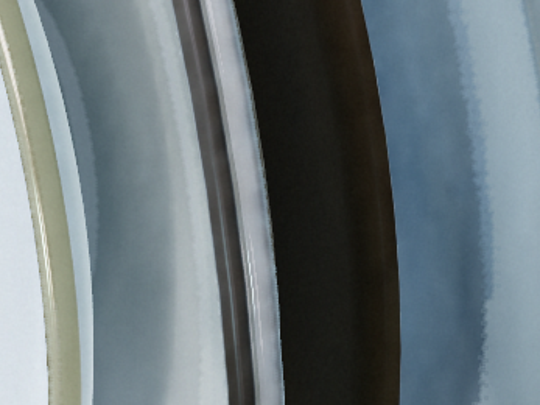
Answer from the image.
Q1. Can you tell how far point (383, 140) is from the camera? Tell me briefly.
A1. About 110 mm from the camera.

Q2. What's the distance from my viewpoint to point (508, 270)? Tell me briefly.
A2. Roughly 132 mm from the viewpoint.

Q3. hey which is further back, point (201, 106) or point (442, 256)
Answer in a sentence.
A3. My answer is point (442, 256).

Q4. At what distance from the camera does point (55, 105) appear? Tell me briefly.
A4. 129 mm.

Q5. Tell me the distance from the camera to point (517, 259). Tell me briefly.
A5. Depth: 129 mm.

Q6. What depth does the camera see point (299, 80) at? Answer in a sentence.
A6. I'd estimate 123 mm.

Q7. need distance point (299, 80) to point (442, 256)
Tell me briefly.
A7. approx 39 mm

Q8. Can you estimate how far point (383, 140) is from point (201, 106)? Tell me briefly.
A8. Estimated: 29 mm.

